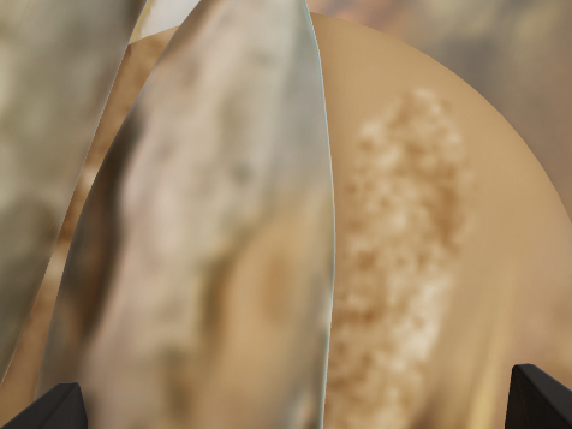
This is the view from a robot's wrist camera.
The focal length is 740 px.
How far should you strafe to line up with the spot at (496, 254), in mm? Roughly 35mm right for the spot at (496, 254).
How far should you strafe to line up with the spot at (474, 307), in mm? Roughly 31mm right for the spot at (474, 307).
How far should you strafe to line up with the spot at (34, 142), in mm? Roughly 38mm left for the spot at (34, 142).
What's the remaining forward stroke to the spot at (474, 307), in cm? It's 2.1cm.
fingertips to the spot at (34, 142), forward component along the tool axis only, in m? Something like 0.019m.
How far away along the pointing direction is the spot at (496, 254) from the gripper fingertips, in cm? 2.6cm.
